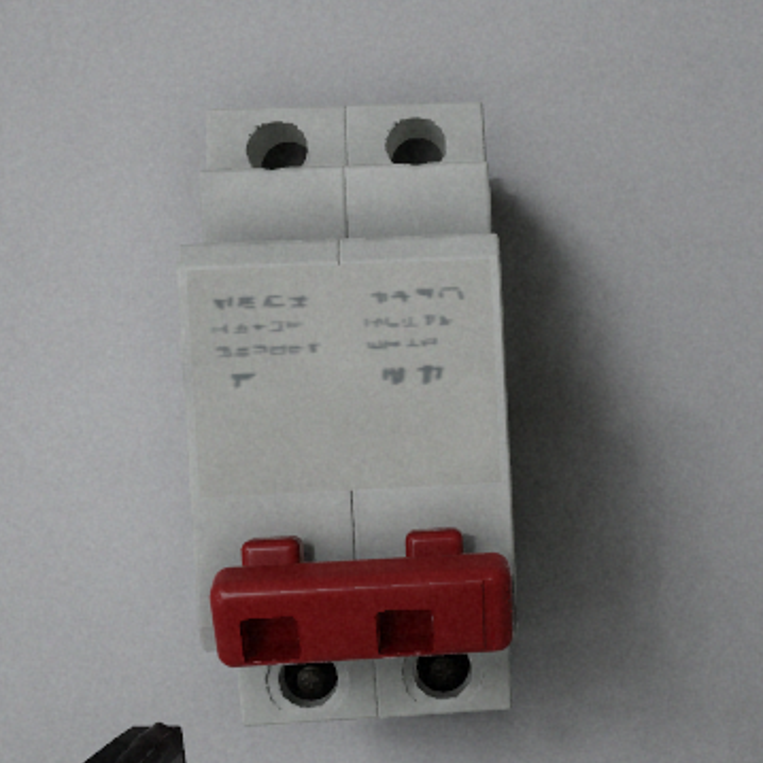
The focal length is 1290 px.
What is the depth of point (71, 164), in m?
0.193
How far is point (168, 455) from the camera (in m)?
0.196
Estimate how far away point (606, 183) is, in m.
0.200
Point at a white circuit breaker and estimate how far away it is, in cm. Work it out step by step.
Location: (381, 211)
Edges: (330, 106), (361, 717)
Span in pixels = √((361 − 330)² + (717 − 106)²) = 612 px
True span ≈ 7.5 cm
Depth = focal length × true span / span in pixels = 1290 × 7.5 / 612 = 15.8 cm
